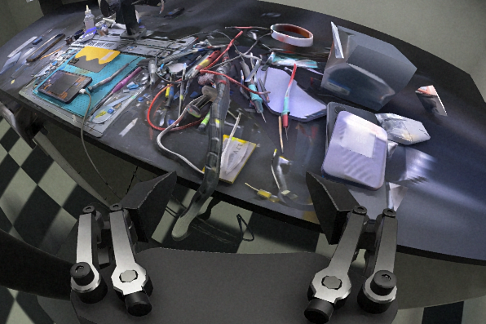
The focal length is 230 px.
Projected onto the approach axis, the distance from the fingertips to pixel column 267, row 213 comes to 8.0 centimeters.
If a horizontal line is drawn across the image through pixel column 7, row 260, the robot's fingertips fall above it.
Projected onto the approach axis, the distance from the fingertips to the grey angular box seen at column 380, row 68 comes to 18.5 centimeters.
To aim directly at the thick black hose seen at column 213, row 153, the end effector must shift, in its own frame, down.
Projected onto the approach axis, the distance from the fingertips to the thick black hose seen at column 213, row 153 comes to 8.4 centimeters.
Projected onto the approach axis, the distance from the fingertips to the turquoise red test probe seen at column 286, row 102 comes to 19.3 centimeters.
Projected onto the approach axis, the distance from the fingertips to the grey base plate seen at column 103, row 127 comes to 16.0 centimeters.
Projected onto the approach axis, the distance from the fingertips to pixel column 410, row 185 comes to 9.2 centimeters.
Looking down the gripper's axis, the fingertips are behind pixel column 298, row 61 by 31.2 centimeters.
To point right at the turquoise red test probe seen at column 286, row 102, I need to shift 6.1 centimeters to the right and 2.5 centimeters up.
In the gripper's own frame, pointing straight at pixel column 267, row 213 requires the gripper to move down.
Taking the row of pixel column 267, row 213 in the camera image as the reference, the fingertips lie above it.
